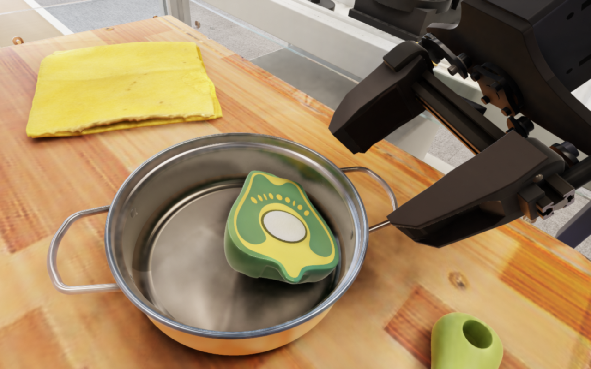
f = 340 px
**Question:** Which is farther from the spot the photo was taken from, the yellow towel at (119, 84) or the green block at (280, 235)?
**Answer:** yellow towel

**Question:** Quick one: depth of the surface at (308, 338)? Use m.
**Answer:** 0.133

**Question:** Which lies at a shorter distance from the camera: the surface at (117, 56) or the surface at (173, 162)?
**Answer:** surface at (173, 162)

